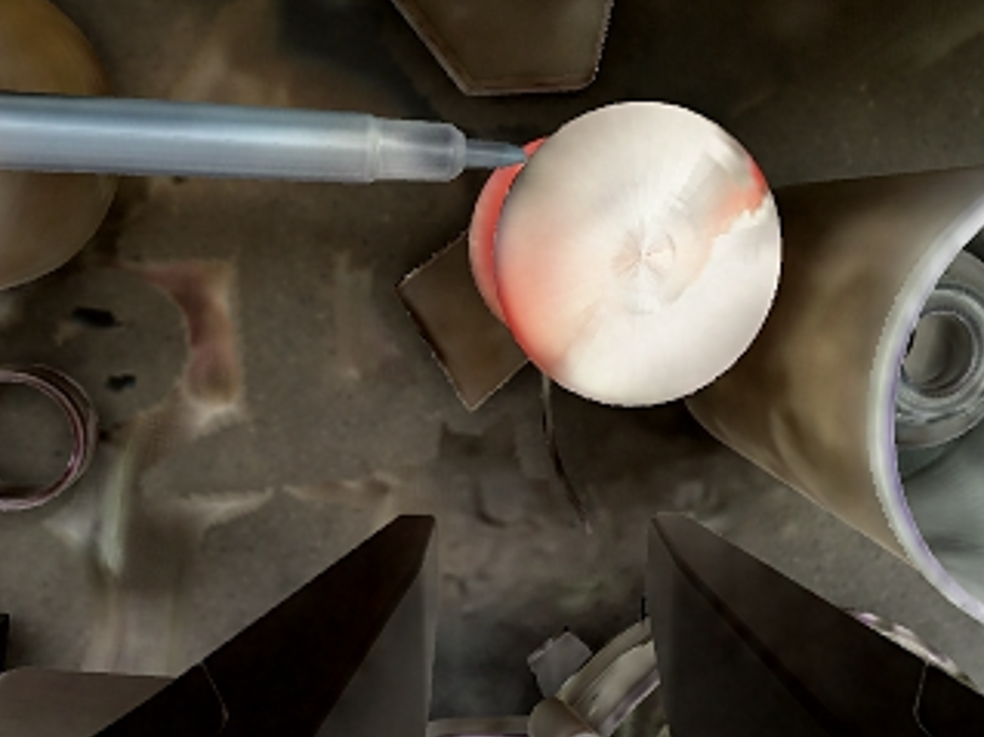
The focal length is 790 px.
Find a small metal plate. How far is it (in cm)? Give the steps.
Position in the image: (492, 353)
Edges: (429, 259), (505, 381)
Size in the image = sqrt((505 - 429)^2 + (381 - 259)^2) = 144 px
True size ≈ 3.9 cm
Depth = focal length * true size / size in the image = 790 * 3.9 / 144 = 21.4 cm
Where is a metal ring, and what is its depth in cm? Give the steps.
Position in the image: (78, 405)
Edges: (13, 363), (13, 508)
Size in the image = 508 - 363 = 145 px
True size ≈ 3.6 cm
Depth = focal length * true size / size in the image = 790 * 3.6 / 145 = 19.6 cm
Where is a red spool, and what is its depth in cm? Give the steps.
Position in the image: (581, 226)
Edges: (518, 342), (752, 159)
Size in the image = sqrt((752 - 518)^2 + (342 - 159)^2) = 297 px
True size ≈ 5.5 cm
Depth = focal length * true size / size in the image = 790 * 5.5 / 297 = 14.6 cm
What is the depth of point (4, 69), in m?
0.14
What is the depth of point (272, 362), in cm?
20.9
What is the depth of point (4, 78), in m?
0.14
